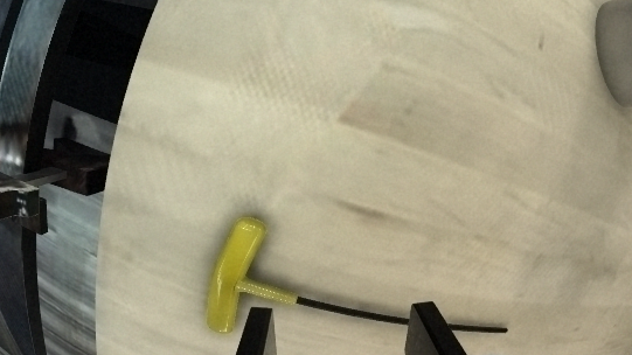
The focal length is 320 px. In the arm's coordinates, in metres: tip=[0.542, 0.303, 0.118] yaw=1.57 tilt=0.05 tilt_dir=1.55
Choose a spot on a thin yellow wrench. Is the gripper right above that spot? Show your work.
Thin yellow wrench: pixel (241, 251)
Spot straight below the gripper: (323, 235)
Gap right in the picture ≈ -0.045 m
Gap up in the picture ≈ -0.004 m
Picture right, in the arm's axes = (cos(yaw), sin(yaw)) = (cos(1.57), sin(1.57)) = (0.001, 1.000)
Picture up, in the arm's axes = (-sin(yaw), cos(yaw)) = (-1.000, 0.001)
Move = gap right × picture right + gap up × picture up = -0.045 × (0.001, 1.000) + (-0.004) × (-1.000, 0.001) = (0.004, -0.045) m
Goal = tip + move = (0.542, 0.303) + (0.004, -0.045) = (0.546, 0.258) m
Distance to move = √(0.004² + (-0.045)²) = 0.045 m
Lined up (within 0.02 m)? 0.045 ≥ 0.02, so no
